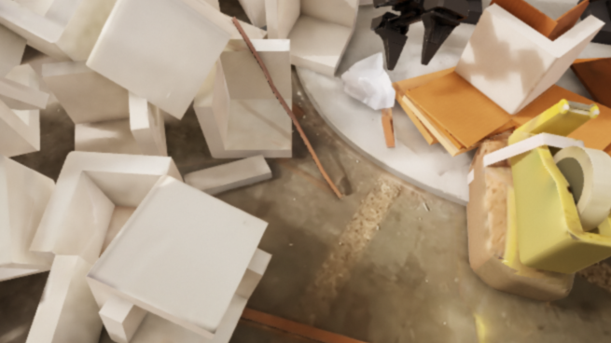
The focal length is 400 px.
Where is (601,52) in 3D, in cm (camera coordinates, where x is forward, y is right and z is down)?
(92.5, 69.5, -27.9)

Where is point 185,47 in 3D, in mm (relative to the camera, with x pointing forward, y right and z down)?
(598, -179, -186)

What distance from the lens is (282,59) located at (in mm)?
725

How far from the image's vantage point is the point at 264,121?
791mm

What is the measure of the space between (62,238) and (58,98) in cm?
26.2

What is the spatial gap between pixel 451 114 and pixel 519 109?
140 mm

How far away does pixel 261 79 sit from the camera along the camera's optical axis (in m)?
0.770

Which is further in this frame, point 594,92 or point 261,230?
point 594,92

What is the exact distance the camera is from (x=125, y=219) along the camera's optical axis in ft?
2.229

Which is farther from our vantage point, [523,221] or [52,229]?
[523,221]

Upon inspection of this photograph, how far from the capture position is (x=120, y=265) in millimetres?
449

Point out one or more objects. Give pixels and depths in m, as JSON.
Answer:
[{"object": "yellow tape dispenser", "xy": [525, 211], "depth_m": 0.589}, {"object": "white foam board", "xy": [531, 61], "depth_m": 0.683}, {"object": "crumpled white sheet", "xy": [361, 80], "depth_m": 0.831}]

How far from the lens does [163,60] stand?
1.980ft

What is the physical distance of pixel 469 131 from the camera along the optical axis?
71.9 cm

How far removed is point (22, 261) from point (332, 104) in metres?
0.584

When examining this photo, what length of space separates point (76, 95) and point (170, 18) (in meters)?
0.235

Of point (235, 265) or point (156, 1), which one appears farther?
point (156, 1)

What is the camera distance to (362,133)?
793 millimetres
